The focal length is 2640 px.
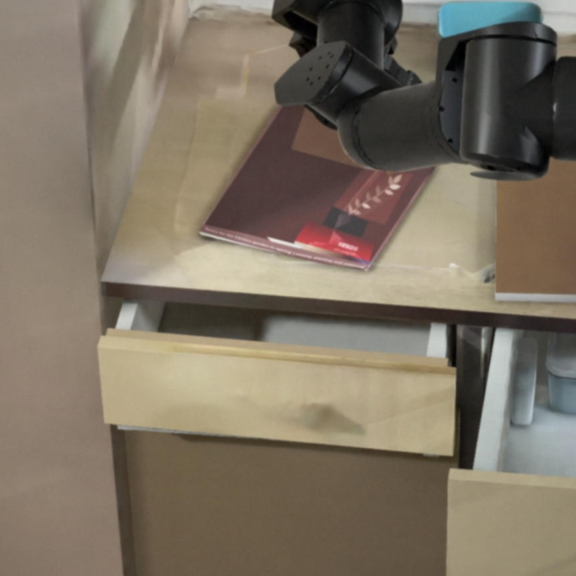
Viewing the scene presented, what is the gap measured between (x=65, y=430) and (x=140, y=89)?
0.424 m

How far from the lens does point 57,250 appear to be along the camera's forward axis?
9.945 feet

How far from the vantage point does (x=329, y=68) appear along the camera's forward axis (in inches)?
108.13

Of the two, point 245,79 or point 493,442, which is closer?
point 493,442

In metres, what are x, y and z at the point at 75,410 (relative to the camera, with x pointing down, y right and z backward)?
(0.148, -0.257, -3.184)

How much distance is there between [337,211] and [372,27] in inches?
11.76

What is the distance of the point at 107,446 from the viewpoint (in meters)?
3.214

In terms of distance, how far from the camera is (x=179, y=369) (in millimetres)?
3010

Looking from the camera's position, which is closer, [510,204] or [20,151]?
[20,151]

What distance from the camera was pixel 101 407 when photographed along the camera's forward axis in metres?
3.175

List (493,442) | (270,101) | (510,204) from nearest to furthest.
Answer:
(493,442) → (510,204) → (270,101)

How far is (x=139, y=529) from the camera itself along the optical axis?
3.290 metres

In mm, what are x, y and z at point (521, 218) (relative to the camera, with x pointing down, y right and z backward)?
(-82, 276, -3119)

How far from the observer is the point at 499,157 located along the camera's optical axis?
2476mm

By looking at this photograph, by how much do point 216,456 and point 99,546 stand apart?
0.237 meters

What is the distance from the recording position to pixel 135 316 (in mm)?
3068

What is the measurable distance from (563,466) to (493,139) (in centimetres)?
66.9

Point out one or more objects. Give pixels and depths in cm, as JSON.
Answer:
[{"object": "lidded blue tub", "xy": [566, 398], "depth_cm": 308.9}]
